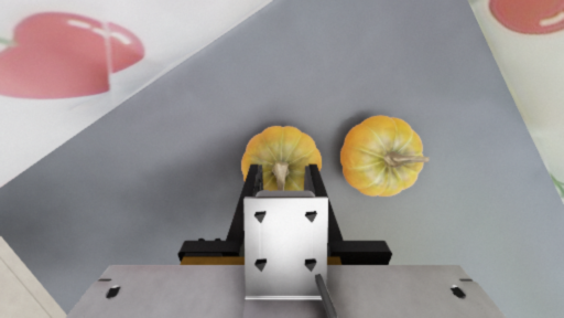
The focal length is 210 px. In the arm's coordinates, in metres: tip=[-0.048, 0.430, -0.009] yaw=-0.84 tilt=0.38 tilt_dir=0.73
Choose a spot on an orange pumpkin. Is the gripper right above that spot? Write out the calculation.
Orange pumpkin: at (376, 149)
Where the gripper would land: (283, 178)
Error right in the image ≈ 0.085 m
Error up in the image ≈ 0.023 m
Image right, in the arm's axes = (cos(yaw), sin(yaw)) = (cos(-0.84), sin(-0.84)) = (0.667, -0.745)
Image up, in the arm's axes = (-sin(yaw), cos(yaw)) = (0.745, 0.667)
Move = error right × image right + error up × image up = 0.085 × (0.667, -0.745) + 0.023 × (0.745, 0.667) = (0.074, -0.048) m
Target = tip + move = (-0.048, 0.430) + (0.074, -0.048) = (0.026, 0.382) m
Length of the move = √(0.074² + (-0.048)²) = 0.088 m
Lined up (within 0.02 m)? 0.088 ≥ 0.02, so no
